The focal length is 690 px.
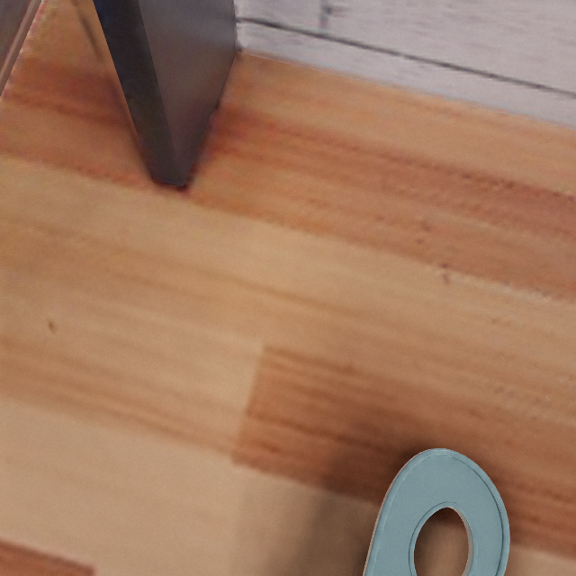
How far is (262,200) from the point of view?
0.184 metres

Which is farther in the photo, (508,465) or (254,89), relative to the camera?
(254,89)

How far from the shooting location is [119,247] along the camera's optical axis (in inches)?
7.11

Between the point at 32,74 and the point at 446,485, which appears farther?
the point at 32,74

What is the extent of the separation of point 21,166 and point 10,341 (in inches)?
1.89

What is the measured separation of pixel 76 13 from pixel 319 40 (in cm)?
7.3

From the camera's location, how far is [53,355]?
17.3 cm

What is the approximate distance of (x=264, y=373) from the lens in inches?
6.76

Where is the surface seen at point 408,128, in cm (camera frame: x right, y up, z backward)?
(3.3, 4.4, -19.0)

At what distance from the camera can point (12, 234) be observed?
18.1 centimetres

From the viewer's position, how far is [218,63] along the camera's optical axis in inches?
7.01

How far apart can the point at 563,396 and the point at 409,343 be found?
0.040 meters

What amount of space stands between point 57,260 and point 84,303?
0.014 metres

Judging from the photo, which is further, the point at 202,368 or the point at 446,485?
the point at 202,368

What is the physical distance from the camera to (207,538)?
0.161m

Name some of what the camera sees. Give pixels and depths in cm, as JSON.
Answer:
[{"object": "light blue hairbrush", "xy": [490, 539], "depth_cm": 14.8}]

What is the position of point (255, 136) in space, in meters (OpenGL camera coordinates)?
(-0.009, 0.042, -0.189)

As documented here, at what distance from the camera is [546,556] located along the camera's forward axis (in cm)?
16.0
